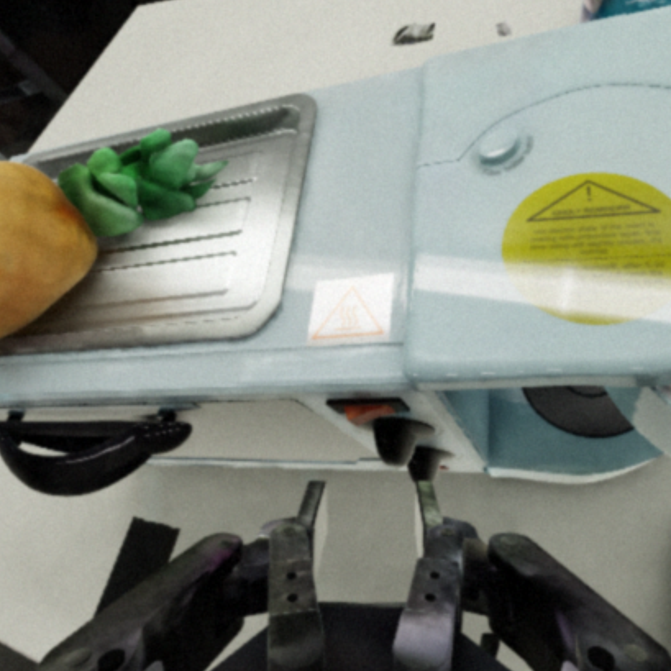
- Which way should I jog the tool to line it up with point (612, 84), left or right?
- Right
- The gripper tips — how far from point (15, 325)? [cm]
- 19.4 centimeters
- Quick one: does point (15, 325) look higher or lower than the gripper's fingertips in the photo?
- Higher
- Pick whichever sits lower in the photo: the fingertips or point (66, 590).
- Point (66, 590)
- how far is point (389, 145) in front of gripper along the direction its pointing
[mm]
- 48 millimeters
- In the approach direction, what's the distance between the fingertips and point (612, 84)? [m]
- 0.018 meters
